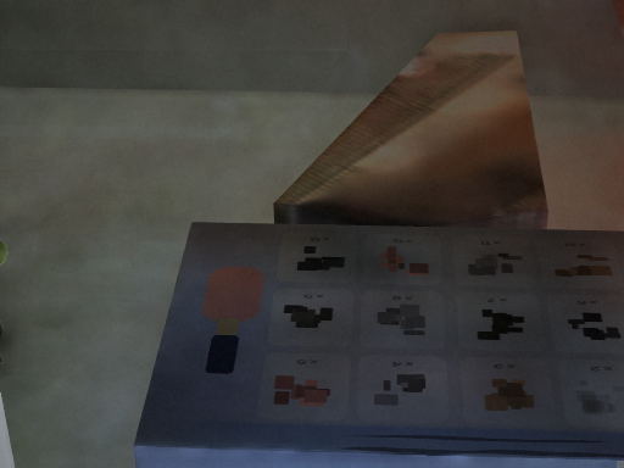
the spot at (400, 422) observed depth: 16.6 inches
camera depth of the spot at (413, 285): 19.2 inches
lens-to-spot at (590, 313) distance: 18.5 inches
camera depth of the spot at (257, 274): 19.5 inches
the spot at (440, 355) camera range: 17.8 inches
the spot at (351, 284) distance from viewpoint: 19.3 inches
